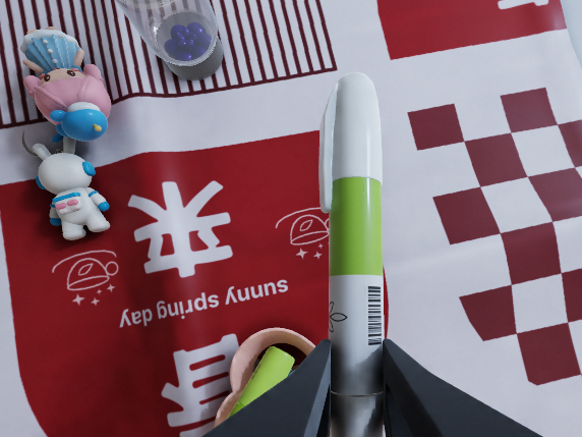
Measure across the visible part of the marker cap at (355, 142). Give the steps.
True size ≈ 2.1 cm
Edge pixels: (319, 142), (381, 142)
Size in the image = 381 - 319 = 62 px
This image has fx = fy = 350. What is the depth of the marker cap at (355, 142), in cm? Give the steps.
Depth = focal length × true size / size in the image = 350 × 2.1 / 62 = 11.9 cm
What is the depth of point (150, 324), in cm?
19.8
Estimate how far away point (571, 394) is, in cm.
21.3
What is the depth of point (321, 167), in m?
0.12
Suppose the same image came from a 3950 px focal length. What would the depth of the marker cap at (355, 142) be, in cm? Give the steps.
Depth = focal length × true size / size in the image = 3950 × 2.1 / 62 = 133.8 cm
